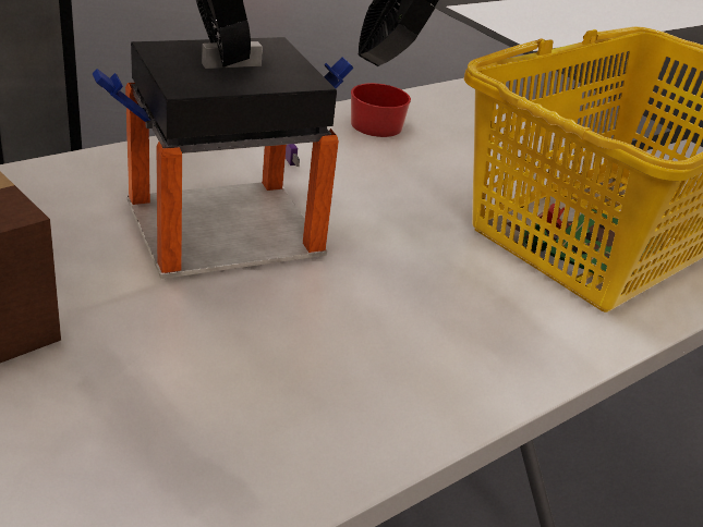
<question>The stand at pixel [186, 241] further away than the yellow basket at pixel [642, 174]?</question>
<answer>Yes</answer>
<question>Looking at this photo, what's the depth of the red container at pixel [391, 102] in centimeters?</question>
<answer>117.3</answer>
<question>150 cm — is the point at [458, 454] closer than that to the camera?</question>
<answer>Yes</answer>
